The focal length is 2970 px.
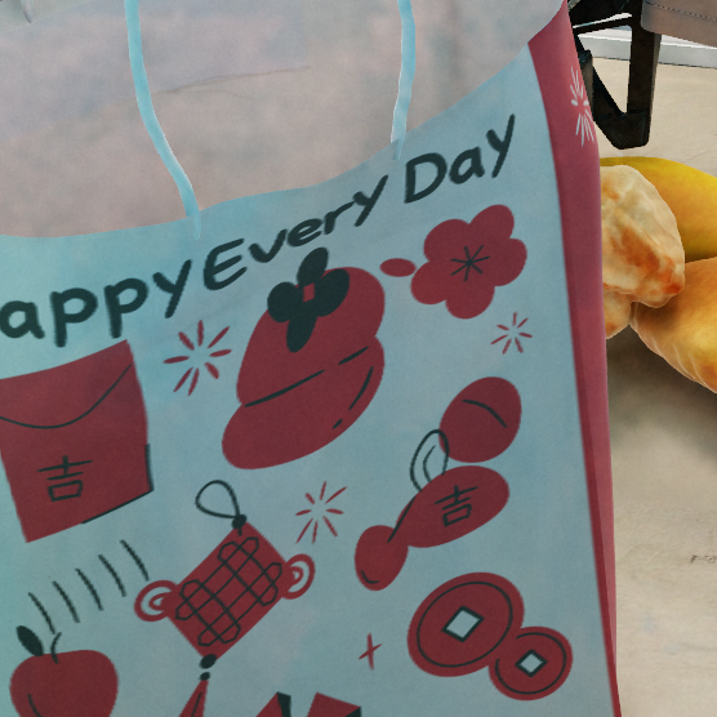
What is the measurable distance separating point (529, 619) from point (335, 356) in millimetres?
131

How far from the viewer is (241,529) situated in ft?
2.887

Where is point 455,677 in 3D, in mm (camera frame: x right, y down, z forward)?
(31, 103, 953)

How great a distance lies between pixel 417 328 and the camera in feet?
2.912

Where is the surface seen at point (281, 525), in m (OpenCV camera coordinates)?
(-0.023, 0.050, 0.890)

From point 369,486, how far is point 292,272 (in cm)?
9.4

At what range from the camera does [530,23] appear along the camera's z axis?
0.939 m

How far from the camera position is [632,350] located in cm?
120.0

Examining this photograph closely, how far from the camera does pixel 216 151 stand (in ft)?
3.229

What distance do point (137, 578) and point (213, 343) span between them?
0.266 ft

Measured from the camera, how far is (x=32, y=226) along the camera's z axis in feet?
3.173

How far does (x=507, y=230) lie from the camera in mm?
881

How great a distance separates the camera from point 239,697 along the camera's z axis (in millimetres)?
913

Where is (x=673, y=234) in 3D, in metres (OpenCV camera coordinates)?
(0.123, -0.048, 1.155)

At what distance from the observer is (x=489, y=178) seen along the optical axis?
0.866 metres
